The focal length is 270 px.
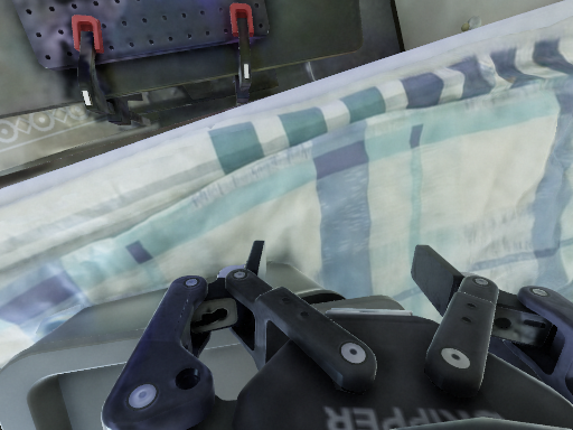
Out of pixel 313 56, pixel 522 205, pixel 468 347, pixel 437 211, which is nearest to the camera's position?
pixel 468 347

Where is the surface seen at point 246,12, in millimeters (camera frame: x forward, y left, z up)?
(366, 55, 279)

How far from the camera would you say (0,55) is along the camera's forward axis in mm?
347

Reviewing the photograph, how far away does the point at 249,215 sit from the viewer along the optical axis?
0.259m

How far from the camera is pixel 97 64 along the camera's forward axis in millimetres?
372

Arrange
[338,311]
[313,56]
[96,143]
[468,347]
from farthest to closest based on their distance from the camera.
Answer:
[96,143], [313,56], [338,311], [468,347]

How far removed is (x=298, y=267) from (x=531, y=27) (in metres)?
0.396

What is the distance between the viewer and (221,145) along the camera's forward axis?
23.9 centimetres

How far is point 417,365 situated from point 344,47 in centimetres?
49.0

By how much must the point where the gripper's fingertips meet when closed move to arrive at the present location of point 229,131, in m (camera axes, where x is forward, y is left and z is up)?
(0.070, 0.082, 0.097)

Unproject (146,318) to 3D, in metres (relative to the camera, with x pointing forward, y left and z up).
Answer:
(0.197, 0.105, -0.077)

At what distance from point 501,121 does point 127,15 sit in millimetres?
487

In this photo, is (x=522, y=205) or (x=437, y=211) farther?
(x=522, y=205)

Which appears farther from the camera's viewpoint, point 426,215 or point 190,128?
point 426,215

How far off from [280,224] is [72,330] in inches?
7.30

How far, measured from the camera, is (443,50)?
30.0 centimetres

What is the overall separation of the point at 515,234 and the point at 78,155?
625 mm

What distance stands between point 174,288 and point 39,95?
0.443 metres

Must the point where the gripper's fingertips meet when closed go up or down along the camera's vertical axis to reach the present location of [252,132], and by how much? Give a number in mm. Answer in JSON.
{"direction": "up", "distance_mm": 97}

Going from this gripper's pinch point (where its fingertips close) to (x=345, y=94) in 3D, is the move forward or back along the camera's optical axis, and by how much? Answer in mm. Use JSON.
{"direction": "forward", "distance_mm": 96}

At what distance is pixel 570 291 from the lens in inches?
15.09

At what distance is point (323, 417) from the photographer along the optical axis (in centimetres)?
5.9

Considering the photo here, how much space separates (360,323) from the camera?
0.088m

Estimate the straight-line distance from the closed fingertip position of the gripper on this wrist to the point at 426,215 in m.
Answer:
0.195

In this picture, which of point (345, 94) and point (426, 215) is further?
point (426, 215)

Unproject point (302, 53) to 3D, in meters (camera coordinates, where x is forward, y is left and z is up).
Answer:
(0.428, -0.026, 0.261)

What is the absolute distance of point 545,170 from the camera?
0.327 metres
